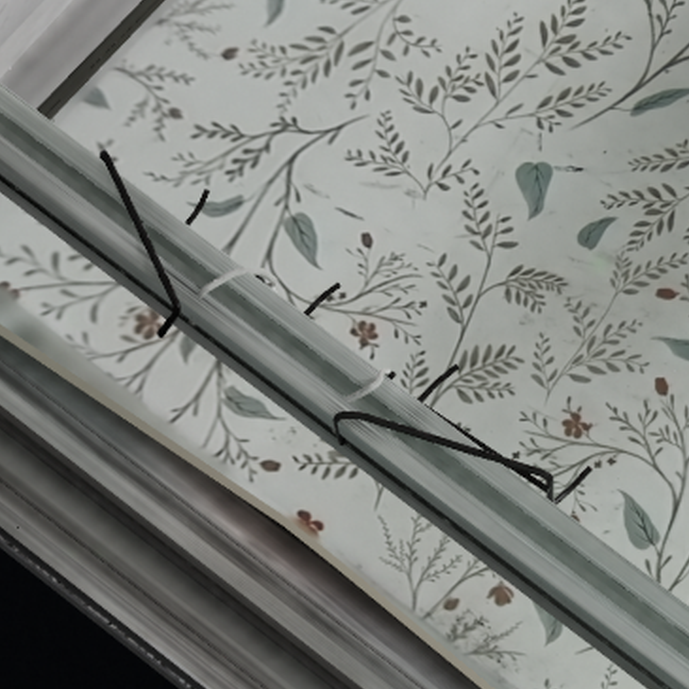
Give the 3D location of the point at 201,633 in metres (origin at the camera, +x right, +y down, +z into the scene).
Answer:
(-0.070, 0.141, 2.748)

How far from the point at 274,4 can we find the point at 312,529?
0.289 m

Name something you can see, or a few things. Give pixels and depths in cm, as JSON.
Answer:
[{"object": "black wire rack", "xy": [550, 491], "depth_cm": 234.3}]

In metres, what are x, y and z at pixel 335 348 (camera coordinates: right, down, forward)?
(-0.004, 0.002, 2.352)

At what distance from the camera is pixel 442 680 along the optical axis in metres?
2.712

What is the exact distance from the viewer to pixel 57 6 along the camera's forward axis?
2852mm

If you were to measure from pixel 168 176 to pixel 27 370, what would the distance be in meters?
0.121

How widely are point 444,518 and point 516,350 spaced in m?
0.435

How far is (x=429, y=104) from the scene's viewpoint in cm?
282.3

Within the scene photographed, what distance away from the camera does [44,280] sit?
109.45 inches

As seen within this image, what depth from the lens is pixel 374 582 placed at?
271.3 centimetres

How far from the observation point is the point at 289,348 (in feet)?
7.747

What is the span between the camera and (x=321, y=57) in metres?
2.834

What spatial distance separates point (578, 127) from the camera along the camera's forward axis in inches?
110.96

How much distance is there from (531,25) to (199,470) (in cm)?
29.0
